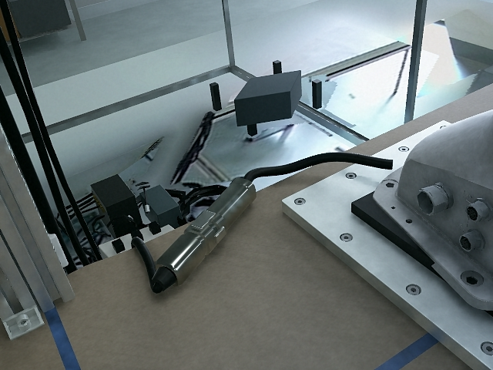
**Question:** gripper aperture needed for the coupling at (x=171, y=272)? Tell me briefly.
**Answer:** Maybe 3.3 centimeters.

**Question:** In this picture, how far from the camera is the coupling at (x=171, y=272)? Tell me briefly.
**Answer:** Looks like 43.5 centimeters.

